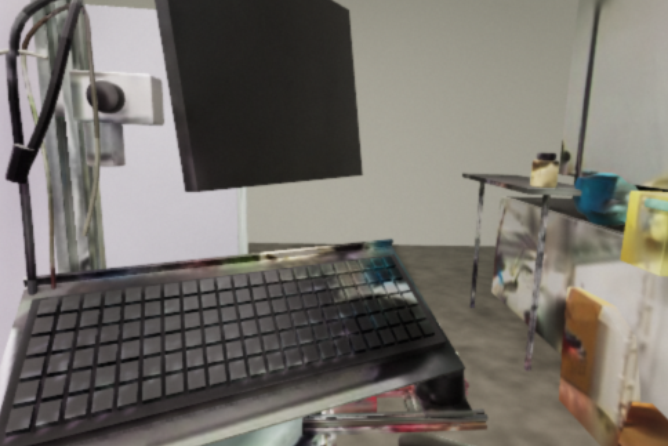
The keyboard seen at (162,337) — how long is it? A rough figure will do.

35 centimeters

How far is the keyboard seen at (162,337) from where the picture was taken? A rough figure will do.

39 centimeters

